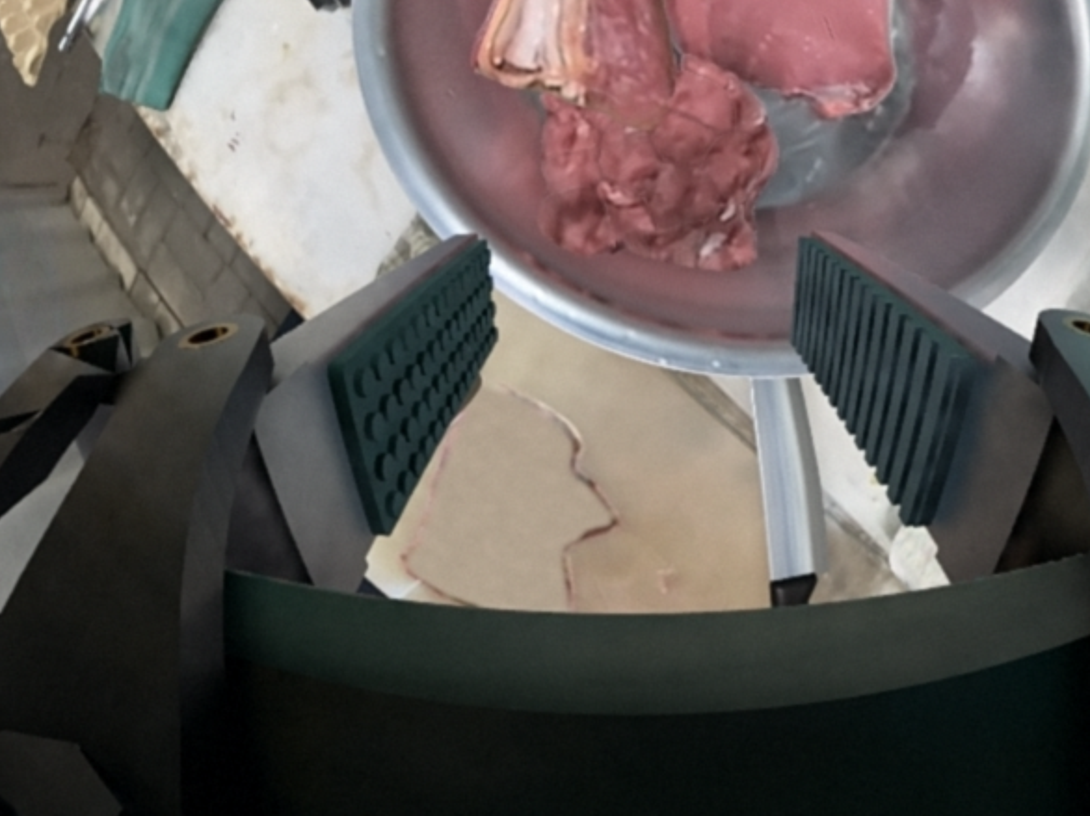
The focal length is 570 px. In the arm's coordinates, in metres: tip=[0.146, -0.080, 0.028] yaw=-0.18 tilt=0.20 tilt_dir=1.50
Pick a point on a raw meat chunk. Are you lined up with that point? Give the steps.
Raw meat chunk: at (711, 103)
Spot straight below the gripper: (646, 261)
Error right in the image: about 0.028 m
Error up in the image: about 0.066 m
Image right, in the arm's axes = (cos(yaw), sin(yaw)) = (cos(-0.18), sin(-0.18)) = (0.984, -0.179)
Image up, in the arm's axes = (-sin(yaw), cos(yaw)) = (0.179, 0.984)
Move = error right * image right + error up * image up = 0.028 * (0.984, -0.179) + 0.066 * (0.179, 0.984) = (0.039, 0.060) m
Target = tip + move = (0.146, -0.080) + (0.039, 0.060) = (0.185, -0.020) m
Length of the move = sqrt(0.039^2 + 0.060^2) = 0.072 m
Lined up (within 0.02 m)? 0.072 >= 0.02, so no
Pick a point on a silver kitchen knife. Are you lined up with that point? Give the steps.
Silver kitchen knife: at (776, 408)
Spot straight below the gripper: (646, 261)
Error right in the image: about 0.063 m
Error up in the image: about -0.071 m
Image right, in the arm's axes = (cos(yaw), sin(yaw)) = (cos(-0.18), sin(-0.18)) = (0.984, -0.179)
Image up, in the arm's axes = (-sin(yaw), cos(yaw)) = (0.179, 0.984)
Move = error right * image right + error up * image up = 0.063 * (0.984, -0.179) + (-0.071) * (0.179, 0.984) = (0.049, -0.081) m
Target = tip + move = (0.146, -0.080) + (0.049, -0.081) = (0.195, -0.161) m
Length of the move = sqrt(0.049^2 + (-0.081)^2) = 0.095 m
Lined up (within 0.02 m)? 0.095 >= 0.02, so no
